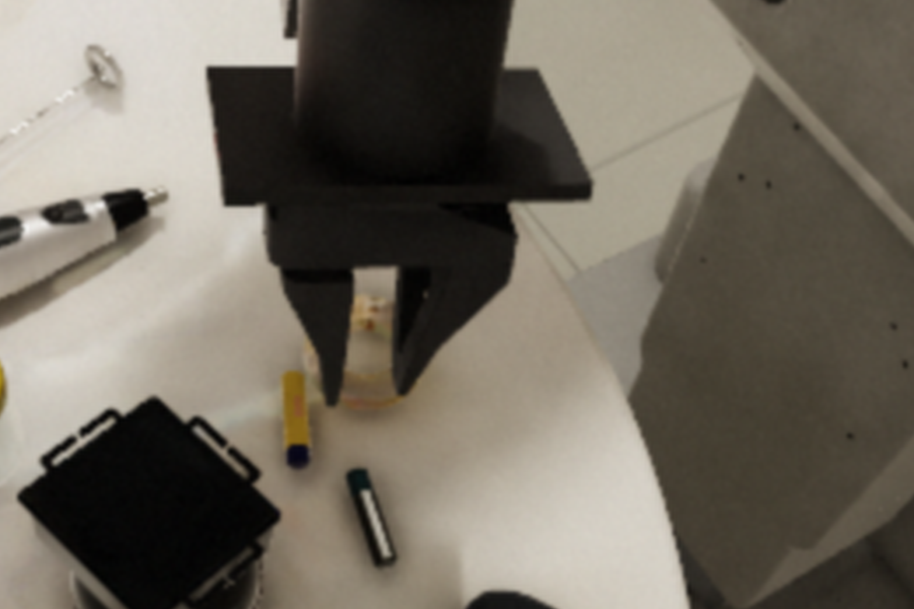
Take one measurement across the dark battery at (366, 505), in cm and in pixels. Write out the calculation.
Actual size ≈ 4.2 cm
Edge pixels: (355, 469), (388, 570)
Size in pixels = √((388 − 355)² + (570 − 469)²) = 106 px
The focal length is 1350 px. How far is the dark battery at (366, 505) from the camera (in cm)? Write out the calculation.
Depth = focal length × actual size / size in pixels = 1350 × 4.2 / 106 = 53.5 cm
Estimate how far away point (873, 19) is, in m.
0.52
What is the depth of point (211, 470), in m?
0.46
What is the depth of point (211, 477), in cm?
45.5
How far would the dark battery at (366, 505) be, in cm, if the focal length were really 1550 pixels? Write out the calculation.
Depth = focal length × actual size / size in pixels = 1550 × 4.2 / 106 = 61.4 cm
